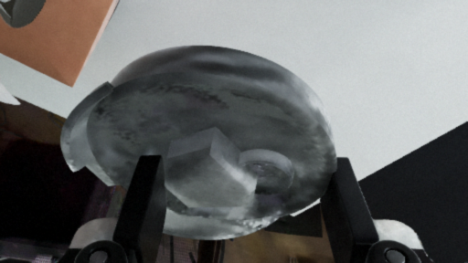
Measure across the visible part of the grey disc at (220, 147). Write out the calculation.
Actual size ≈ 7.9 cm
Endpoints: (115, 76), (307, 206)
Apparent size = √((307 − 115)² + (206 − 76)²) = 232 px
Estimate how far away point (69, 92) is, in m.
0.54
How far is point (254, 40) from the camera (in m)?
0.43
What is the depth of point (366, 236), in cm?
10.1
